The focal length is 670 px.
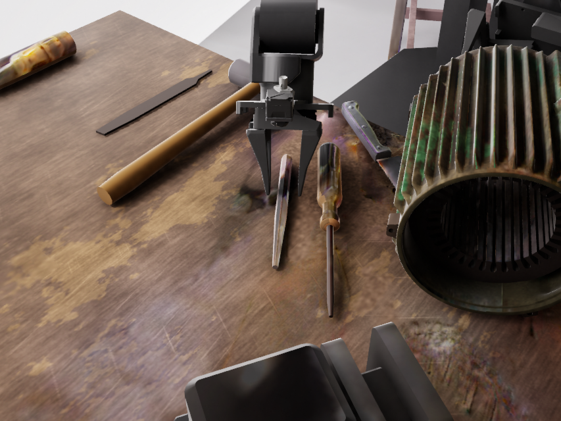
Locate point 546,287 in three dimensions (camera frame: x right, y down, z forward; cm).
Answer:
(24.8, 7.2, 62.3)

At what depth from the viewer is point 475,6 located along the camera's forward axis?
4.065ft

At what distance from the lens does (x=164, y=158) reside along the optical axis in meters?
0.783

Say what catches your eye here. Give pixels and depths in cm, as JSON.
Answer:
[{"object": "amber handled screwdriver", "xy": [326, 191], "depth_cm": 72.7}, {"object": "dark flat metal file", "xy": [139, 112], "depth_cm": 88.0}, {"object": "wooden stool", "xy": [410, 12], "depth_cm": 205.2}, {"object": "pointed metal bar", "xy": [283, 175], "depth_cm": 76.9}, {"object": "silver handled knife", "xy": [374, 147], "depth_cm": 80.3}, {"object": "ribbed motor housing", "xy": [511, 197], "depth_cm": 69.8}]

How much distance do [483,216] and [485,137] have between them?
5.50 inches

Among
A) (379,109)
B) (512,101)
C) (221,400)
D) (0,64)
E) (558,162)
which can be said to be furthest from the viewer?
(379,109)

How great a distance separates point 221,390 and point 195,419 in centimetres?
2.5

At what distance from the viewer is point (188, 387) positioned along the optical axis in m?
0.460

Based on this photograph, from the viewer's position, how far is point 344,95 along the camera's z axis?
156.3 centimetres

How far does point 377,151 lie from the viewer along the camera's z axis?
79.8 centimetres

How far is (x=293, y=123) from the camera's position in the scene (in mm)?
702

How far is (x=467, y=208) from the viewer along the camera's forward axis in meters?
0.678

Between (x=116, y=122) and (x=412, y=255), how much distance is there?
0.439 m

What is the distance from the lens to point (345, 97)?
155.7 centimetres

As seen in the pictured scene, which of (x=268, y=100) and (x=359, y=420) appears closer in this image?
(x=359, y=420)

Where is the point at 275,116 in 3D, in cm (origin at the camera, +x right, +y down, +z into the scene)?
(-0.4, -8.9, 63.6)

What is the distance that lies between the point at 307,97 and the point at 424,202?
186 mm

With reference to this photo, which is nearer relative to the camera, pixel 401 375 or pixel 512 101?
pixel 401 375
